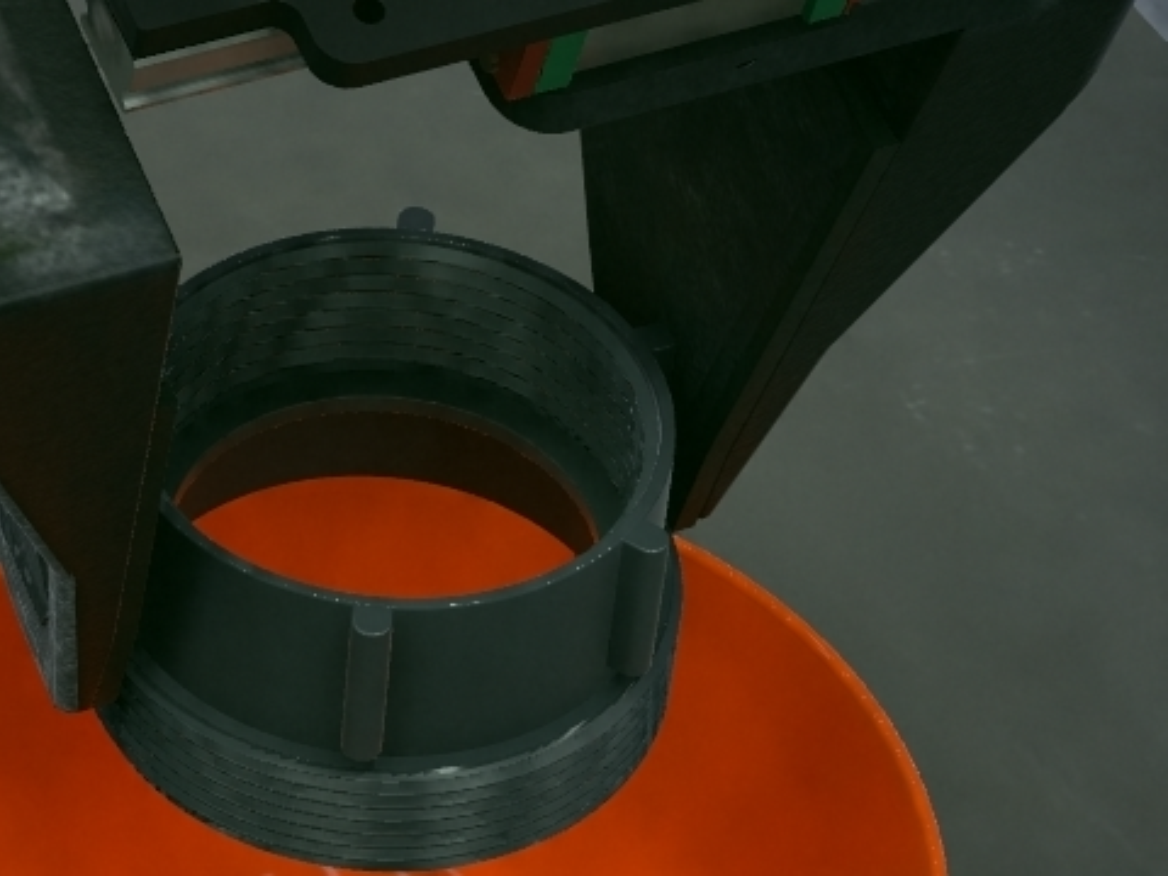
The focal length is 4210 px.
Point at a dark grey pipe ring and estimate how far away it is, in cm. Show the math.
Pixel: (305, 378)
Edges: (350, 868), (472, 238)
Apparent size = √((472 − 350)² + (868 − 238)²) = 642 px
Actual size ≈ 6.1 cm
Depth = focal length × actual size / apparent size = 4210 × 6.1 / 642 = 40.0 cm
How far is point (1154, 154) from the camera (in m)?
0.606
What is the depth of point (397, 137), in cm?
59.8
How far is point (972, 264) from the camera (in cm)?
58.5
